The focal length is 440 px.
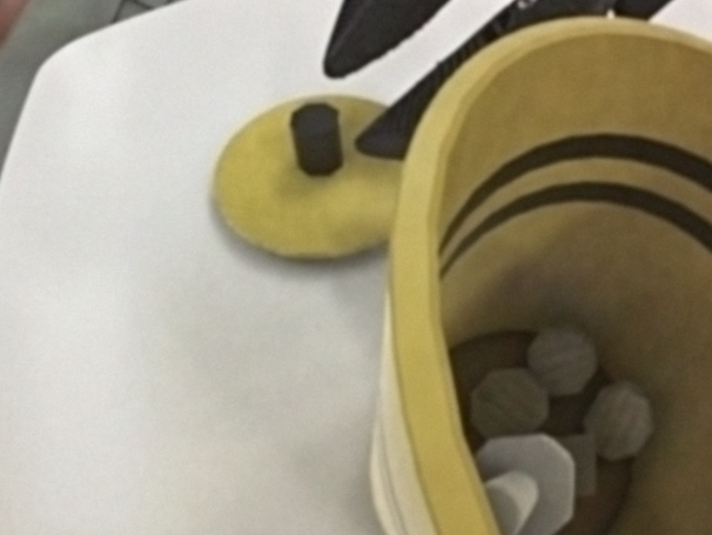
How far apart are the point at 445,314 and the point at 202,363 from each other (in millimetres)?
82

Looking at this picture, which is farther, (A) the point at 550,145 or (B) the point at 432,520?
(A) the point at 550,145

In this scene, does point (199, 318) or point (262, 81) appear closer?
point (199, 318)

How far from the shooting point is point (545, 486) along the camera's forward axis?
1.84 inches

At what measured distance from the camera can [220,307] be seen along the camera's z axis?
0.477 feet

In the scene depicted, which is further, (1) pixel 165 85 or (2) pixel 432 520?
(1) pixel 165 85

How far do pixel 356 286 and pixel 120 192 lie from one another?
0.117 meters

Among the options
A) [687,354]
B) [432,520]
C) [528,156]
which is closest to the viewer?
[432,520]

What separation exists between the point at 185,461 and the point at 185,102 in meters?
0.178

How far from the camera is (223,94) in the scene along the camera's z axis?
210 mm

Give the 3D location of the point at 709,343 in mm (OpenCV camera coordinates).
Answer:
(83, 20, 79)

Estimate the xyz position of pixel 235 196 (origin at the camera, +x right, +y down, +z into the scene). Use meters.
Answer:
(-0.046, -0.027, 0.160)

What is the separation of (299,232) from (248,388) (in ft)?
0.183

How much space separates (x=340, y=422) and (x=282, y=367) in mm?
25

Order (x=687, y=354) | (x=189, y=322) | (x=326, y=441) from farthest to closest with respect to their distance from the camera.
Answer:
(x=189, y=322), (x=326, y=441), (x=687, y=354)

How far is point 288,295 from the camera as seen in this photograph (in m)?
0.147

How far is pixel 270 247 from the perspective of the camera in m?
0.148

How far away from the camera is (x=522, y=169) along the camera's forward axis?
6.6cm

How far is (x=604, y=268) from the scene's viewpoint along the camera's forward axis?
0.096 meters

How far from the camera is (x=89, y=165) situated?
0.188m

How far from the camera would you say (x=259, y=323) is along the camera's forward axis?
142mm

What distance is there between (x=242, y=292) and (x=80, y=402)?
2.79 inches

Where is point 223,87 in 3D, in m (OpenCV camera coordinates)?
(-0.070, -0.097, 0.214)
